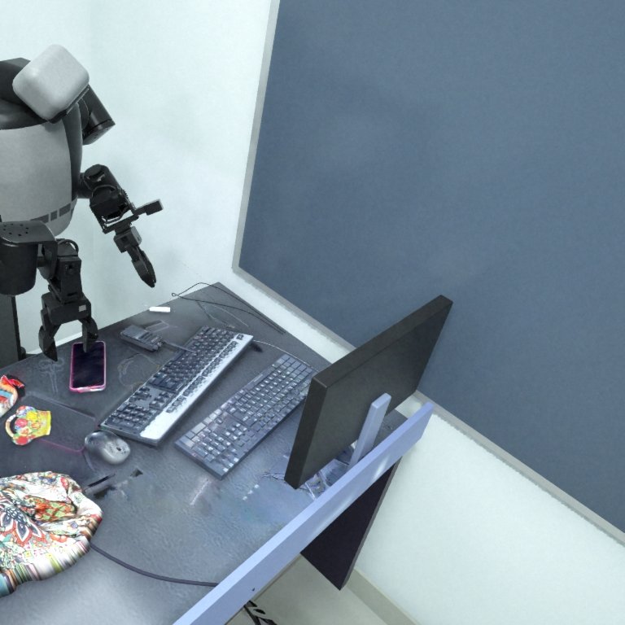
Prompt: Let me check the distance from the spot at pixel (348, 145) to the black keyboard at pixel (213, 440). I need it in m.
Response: Approximately 0.76 m

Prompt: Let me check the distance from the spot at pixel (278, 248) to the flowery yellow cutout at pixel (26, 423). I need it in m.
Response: Approximately 0.78 m

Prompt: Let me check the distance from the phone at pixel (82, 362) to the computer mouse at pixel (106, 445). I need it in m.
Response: Approximately 0.30 m

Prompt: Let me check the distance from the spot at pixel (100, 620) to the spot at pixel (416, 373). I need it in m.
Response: Approximately 0.81 m

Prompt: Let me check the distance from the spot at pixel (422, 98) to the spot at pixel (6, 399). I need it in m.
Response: Approximately 1.13 m

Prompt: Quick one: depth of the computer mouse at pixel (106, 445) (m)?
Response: Approximately 1.26 m

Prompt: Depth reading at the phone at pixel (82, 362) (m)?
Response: Approximately 1.47 m

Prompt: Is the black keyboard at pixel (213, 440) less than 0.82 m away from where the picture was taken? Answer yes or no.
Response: No

